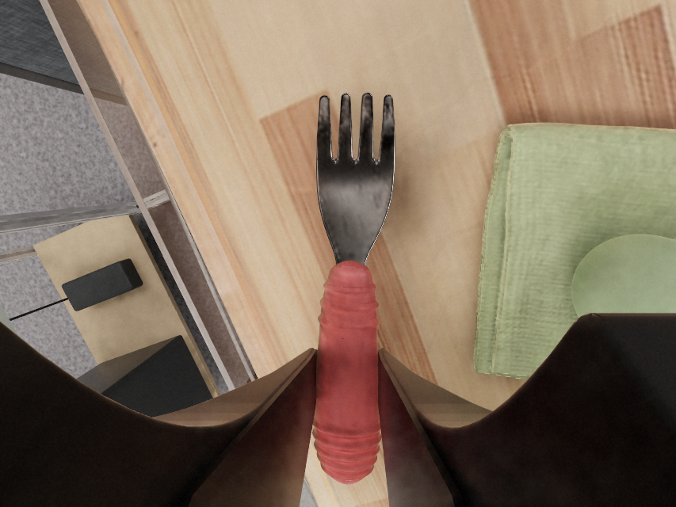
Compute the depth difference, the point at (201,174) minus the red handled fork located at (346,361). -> 4.4 centimetres.
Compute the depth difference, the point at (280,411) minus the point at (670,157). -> -4.8 centimetres.
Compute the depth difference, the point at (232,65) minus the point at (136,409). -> -46.2 centimetres.
